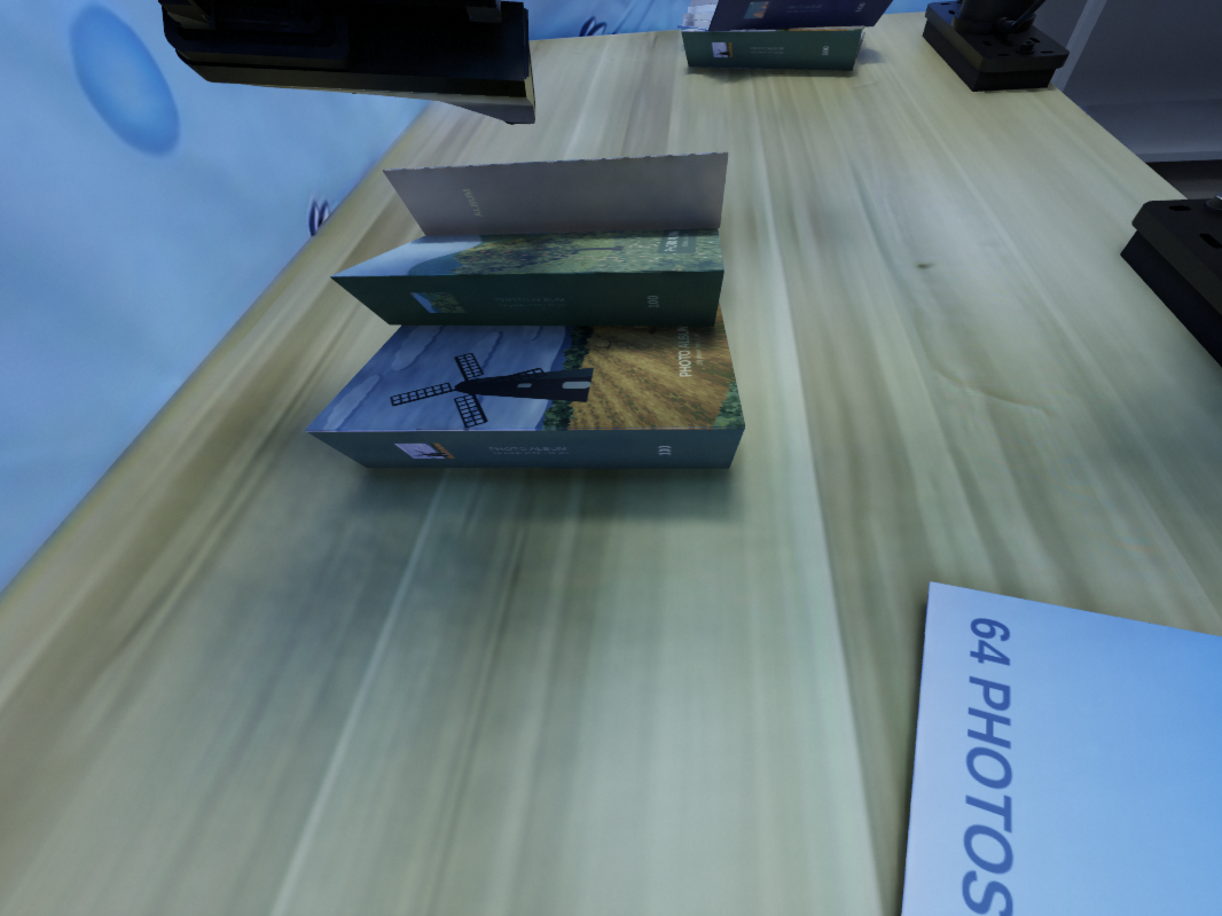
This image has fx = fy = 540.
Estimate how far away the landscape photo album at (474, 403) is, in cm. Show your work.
True size ≈ 17.6 cm
Edge pixels: (317, 415), (736, 384)
Size in pixels = √((736 - 317)² + (415 - 384)²) = 420 px
Depth = focal length · true size / size in pixels = 540 · 17.6 / 420 = 22.6 cm
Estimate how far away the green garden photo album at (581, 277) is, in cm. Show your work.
True size ≈ 17.7 cm
Edge pixels: (331, 277), (723, 277)
Size in pixels = 723 - 331 = 392 px
Depth = focal length · true size / size in pixels = 540 · 17.7 / 392 = 24.4 cm
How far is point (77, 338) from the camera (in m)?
0.260
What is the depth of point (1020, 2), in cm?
49.7
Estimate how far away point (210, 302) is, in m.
0.339
